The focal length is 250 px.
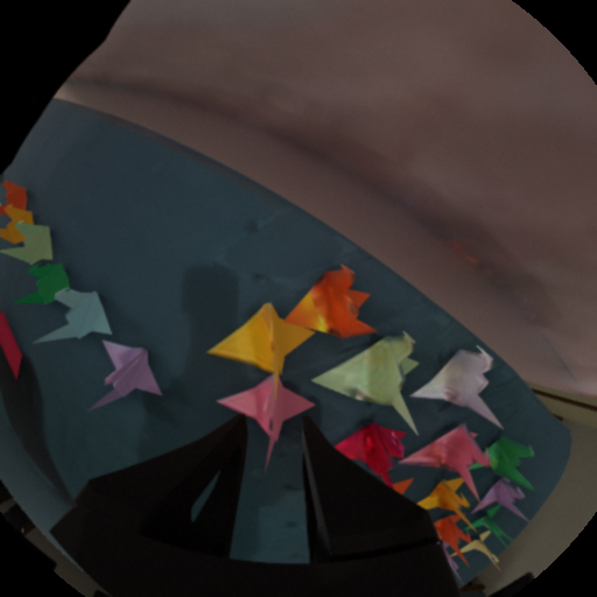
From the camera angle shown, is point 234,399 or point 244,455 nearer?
point 244,455

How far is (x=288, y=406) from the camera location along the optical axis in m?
0.13

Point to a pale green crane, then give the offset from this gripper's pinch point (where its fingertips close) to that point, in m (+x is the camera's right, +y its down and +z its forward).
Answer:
(350, 377), offset (0.039, -0.013, 0.031)

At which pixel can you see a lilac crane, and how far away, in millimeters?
(130, 367), 118 millimeters

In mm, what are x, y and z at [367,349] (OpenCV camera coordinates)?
(38, 28, 133)

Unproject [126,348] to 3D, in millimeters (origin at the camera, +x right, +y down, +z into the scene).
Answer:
(-110, 32, 134)

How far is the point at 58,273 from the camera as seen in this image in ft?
0.42

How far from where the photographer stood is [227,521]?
2.45 inches

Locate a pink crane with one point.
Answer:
(286, 406)

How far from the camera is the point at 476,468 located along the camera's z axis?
127 millimetres

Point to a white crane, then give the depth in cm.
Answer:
(462, 374), 12.8 cm

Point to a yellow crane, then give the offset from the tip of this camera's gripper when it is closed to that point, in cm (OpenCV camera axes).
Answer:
(261, 349), offset (-0.9, -3.0, 2.9)

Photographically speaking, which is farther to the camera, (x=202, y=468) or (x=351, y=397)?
(x=351, y=397)

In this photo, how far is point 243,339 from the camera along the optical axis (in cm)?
13.4

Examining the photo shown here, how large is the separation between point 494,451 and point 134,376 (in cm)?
25.9

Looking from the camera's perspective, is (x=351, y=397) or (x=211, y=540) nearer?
(x=211, y=540)

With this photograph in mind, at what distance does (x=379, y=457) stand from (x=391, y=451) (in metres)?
0.02

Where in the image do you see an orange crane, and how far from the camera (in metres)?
[318,311], 0.135 metres

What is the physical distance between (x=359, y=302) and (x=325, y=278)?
0.03 metres

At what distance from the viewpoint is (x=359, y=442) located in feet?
0.43

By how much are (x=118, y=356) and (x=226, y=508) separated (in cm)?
12.0

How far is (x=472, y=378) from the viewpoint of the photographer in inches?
4.64

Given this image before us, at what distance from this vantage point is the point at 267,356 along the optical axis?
12.9 cm
